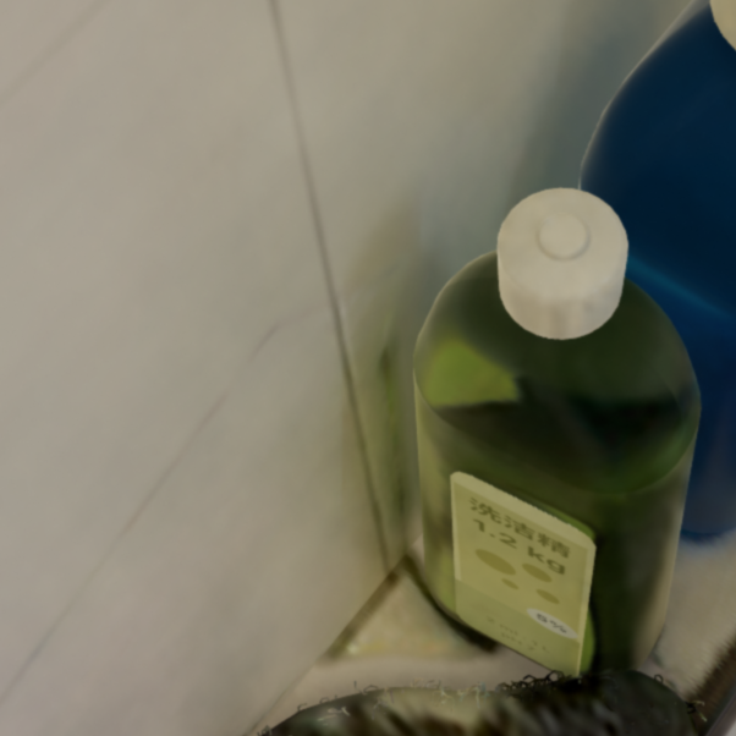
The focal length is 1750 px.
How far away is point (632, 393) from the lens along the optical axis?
43.4 cm

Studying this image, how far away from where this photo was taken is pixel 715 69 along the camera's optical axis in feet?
1.48

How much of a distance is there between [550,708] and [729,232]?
205 millimetres

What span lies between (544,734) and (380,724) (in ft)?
0.18

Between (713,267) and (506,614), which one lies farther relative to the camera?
(506,614)

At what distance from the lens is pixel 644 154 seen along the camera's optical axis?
46.8 cm

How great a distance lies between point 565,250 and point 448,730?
0.24 metres

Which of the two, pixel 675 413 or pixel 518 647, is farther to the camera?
pixel 518 647

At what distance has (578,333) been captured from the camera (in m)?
0.42

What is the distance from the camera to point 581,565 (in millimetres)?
503

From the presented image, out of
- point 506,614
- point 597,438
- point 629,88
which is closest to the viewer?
point 597,438

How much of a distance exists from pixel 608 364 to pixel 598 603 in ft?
0.43

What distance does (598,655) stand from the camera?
58.7 centimetres

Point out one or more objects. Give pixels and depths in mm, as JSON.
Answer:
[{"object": "green detergent bottle", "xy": [501, 473], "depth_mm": 482}]

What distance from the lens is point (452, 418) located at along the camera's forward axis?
0.47 metres

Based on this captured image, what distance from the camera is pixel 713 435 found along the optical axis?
0.56 meters

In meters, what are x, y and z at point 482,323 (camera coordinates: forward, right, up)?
(0.438, 0.029, 0.011)

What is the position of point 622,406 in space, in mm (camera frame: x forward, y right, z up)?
(435, 63, -10)
